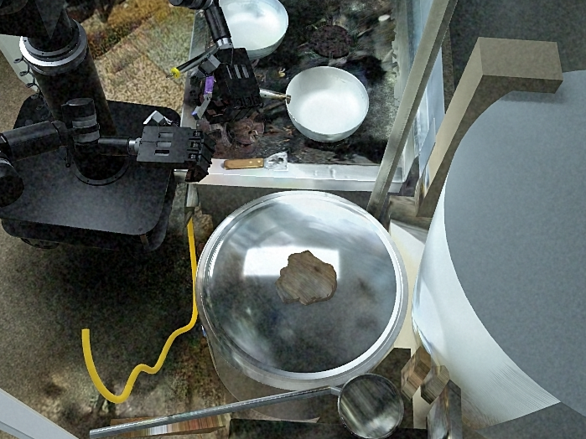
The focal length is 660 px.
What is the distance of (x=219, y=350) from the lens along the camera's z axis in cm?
165.5

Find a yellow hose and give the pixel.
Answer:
(95, 377)

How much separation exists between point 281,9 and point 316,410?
1247 mm

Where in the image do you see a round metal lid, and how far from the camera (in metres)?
(245, 262), 1.730 metres

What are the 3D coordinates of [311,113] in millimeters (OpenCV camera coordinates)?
(56, -321, 1990)

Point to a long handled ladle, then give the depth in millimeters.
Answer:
[370,393], 1613 millimeters

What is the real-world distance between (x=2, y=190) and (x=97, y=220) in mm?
709

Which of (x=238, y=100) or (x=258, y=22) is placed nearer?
(x=238, y=100)

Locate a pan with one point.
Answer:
[334, 106]

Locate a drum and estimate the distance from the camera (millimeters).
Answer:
(251, 387), 1795 millimeters

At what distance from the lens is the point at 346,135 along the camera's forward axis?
188.7 cm

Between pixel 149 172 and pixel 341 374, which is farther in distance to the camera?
pixel 149 172

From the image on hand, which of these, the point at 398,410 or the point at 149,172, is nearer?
the point at 398,410

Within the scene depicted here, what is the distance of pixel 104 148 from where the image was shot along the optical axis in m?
1.729

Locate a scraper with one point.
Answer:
[280, 162]

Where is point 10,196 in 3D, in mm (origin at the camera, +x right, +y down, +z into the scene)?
(-661, -54, 1524)

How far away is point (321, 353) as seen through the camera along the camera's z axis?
1.633 metres

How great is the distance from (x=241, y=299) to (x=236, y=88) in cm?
55.8

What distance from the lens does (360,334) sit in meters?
1.661

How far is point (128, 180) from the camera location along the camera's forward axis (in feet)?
7.468

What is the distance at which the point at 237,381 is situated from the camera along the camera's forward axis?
1841 mm

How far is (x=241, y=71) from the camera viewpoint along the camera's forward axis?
176.8 centimetres

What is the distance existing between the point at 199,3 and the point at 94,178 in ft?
2.647
